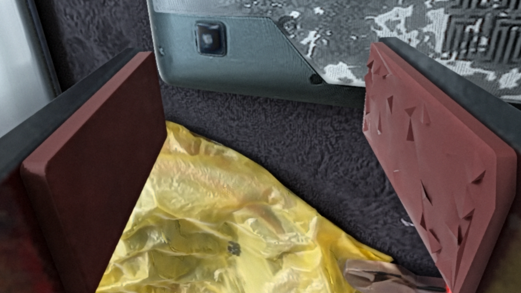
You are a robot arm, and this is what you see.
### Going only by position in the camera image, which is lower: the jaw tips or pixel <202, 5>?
In the camera image, the jaw tips appear lower than pixel <202, 5>.

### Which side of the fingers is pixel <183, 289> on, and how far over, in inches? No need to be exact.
Should be 2 inches to the left.

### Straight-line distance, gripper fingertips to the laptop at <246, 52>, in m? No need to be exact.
About 0.08 metres from the laptop at <246, 52>.

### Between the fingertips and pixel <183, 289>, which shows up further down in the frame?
Pixel <183, 289> is further down in the frame.

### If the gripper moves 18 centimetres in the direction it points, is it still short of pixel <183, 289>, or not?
No.

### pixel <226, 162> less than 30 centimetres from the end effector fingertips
Yes.

